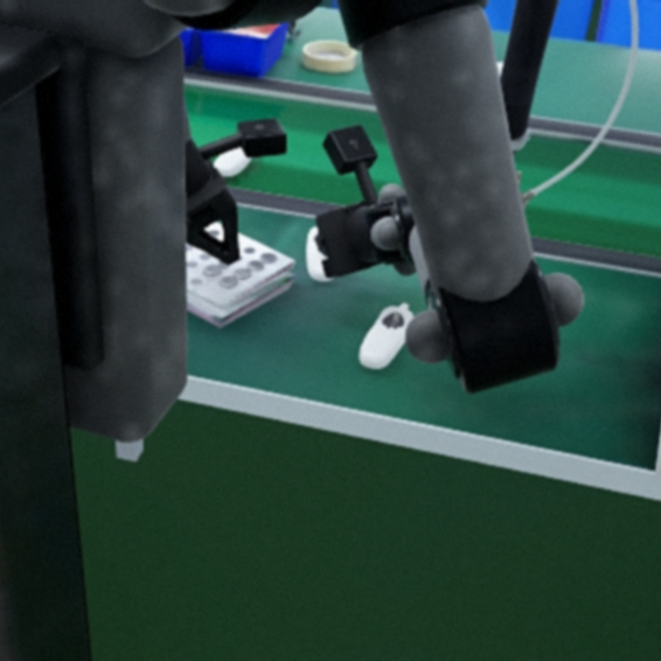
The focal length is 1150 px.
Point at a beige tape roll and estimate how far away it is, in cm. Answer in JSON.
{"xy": [313, 58], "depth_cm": 174.8}
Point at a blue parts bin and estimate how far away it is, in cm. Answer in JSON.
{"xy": [250, 63], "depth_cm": 171.1}
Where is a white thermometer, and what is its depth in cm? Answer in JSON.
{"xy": [383, 340], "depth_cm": 115.0}
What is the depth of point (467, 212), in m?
0.696
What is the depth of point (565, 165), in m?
1.541
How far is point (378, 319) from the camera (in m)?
1.196
